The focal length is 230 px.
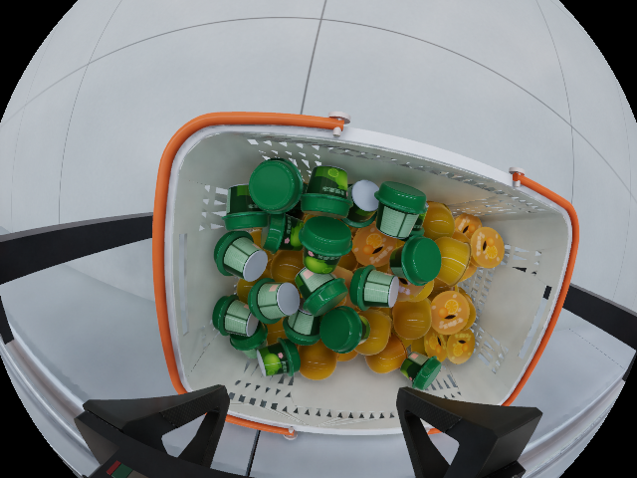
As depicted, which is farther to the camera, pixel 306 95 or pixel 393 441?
pixel 306 95

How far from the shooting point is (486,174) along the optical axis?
6.63 inches

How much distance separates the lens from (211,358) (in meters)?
0.267

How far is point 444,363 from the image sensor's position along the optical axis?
337mm

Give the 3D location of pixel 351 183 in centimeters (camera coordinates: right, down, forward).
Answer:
(4.5, -7.5, 30.7)

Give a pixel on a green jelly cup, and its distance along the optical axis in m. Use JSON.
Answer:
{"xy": [326, 245], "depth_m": 0.225}

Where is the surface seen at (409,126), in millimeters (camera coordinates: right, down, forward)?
(174, -213, 387)

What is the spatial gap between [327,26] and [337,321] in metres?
0.555

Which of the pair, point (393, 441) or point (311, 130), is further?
point (393, 441)

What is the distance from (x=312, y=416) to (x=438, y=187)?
0.319 metres

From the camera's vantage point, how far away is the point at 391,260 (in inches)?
10.85

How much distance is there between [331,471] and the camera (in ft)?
0.565

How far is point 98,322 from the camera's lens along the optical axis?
30.7cm

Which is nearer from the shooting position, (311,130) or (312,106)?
(311,130)

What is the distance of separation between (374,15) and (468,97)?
27.9 cm

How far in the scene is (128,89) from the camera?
37.0 cm

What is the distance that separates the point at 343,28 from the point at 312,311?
53.9 cm

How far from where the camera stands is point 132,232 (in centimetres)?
30.6
